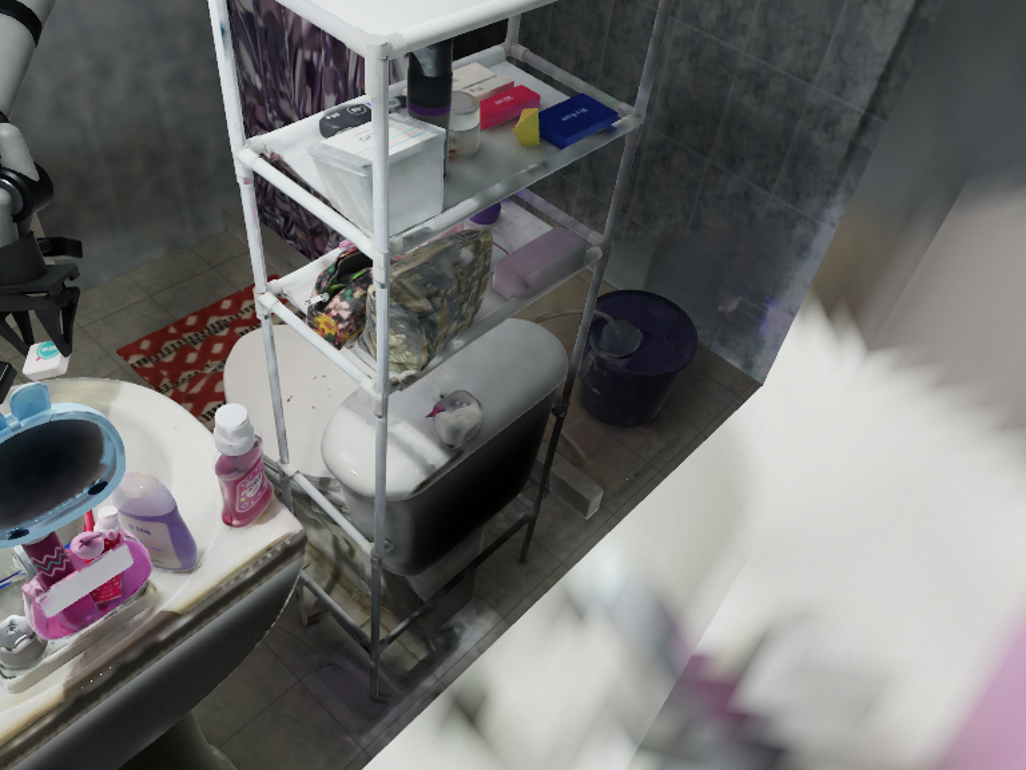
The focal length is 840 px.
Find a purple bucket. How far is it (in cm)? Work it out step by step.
Location: (629, 391)
Edges: (619, 426), (655, 294)
Apparent size = √((655 − 619)² + (426 − 294)²) = 137 px
Physical size ≈ 38.1 cm
Depth = focal length × physical size ÷ apparent size = 840 × 38.1 ÷ 137 = 233.6 cm
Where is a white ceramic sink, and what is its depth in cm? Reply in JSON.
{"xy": [127, 735], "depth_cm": 99.0}
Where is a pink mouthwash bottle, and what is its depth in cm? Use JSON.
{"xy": [237, 505], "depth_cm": 99.9}
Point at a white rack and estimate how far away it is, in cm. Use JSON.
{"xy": [393, 35], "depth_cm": 71.2}
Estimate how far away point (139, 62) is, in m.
2.14
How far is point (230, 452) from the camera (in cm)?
93.6
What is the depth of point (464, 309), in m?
1.08
